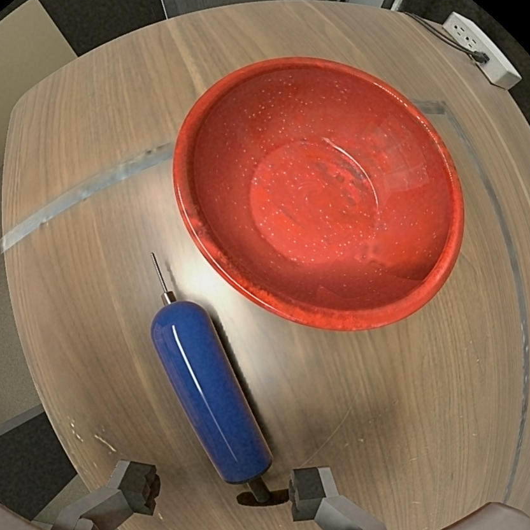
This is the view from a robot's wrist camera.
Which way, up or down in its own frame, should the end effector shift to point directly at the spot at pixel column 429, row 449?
Down

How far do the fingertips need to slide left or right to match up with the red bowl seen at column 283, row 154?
Right 3.6 centimetres

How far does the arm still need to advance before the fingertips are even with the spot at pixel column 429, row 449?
5.3 centimetres

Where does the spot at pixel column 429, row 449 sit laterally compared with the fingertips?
Right 17.2 centimetres

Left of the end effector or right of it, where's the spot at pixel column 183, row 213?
Left

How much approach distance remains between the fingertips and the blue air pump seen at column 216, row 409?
3.9 centimetres

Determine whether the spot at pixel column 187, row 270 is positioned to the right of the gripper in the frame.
No

